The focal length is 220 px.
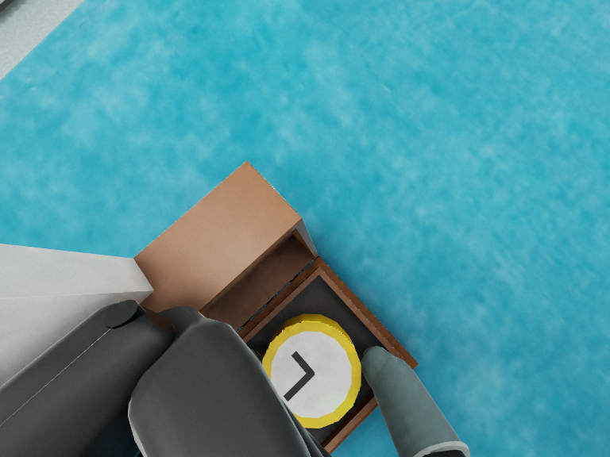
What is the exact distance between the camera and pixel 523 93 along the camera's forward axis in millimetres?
143

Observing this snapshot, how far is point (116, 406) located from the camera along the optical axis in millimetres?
26

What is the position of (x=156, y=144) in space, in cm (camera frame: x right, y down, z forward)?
(-9.4, -5.3, 14.1)

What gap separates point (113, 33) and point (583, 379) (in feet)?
1.17

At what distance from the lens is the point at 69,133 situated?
0.14 m

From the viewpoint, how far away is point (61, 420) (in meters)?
0.02

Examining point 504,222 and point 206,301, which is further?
point 504,222

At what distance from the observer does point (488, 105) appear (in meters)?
0.14

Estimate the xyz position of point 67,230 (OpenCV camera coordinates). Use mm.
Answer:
(-144, 1, 134)

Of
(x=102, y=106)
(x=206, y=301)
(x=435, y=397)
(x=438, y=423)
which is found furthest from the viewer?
(x=102, y=106)

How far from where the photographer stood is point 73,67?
0.15 meters

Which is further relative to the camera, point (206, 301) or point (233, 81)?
point (233, 81)

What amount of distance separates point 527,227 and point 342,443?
162mm

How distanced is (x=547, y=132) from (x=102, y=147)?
280 millimetres

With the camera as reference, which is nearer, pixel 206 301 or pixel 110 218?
pixel 206 301

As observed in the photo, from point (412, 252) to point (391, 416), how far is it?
8.0 centimetres

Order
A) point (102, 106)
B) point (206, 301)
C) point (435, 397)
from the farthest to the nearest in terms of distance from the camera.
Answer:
1. point (102, 106)
2. point (435, 397)
3. point (206, 301)

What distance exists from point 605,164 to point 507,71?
8.3cm

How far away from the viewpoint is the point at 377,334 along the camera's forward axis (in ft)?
0.37

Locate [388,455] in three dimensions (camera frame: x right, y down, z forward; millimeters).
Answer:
(45, 121, 118)

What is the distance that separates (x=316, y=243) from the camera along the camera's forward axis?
132mm

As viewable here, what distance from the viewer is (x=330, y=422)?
100mm

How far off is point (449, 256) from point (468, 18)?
161 millimetres
